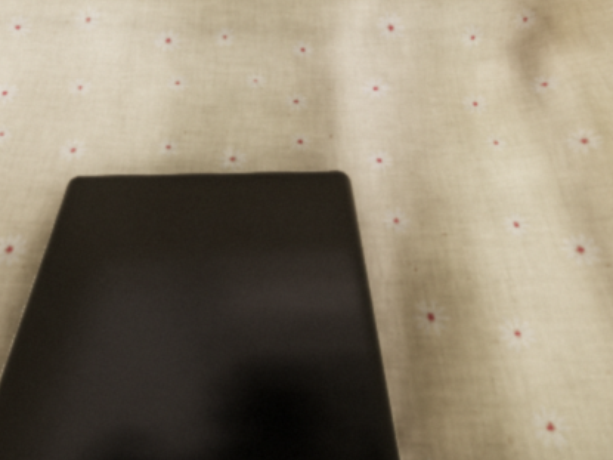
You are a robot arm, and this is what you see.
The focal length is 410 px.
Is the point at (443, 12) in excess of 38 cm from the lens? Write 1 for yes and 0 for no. 0
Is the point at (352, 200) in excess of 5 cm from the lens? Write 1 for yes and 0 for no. 1
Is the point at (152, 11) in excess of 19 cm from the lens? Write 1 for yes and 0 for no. 0
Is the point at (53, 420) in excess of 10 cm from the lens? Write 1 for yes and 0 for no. 0
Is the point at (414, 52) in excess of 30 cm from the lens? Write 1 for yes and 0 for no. 0
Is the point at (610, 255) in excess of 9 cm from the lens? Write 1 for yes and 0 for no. 1
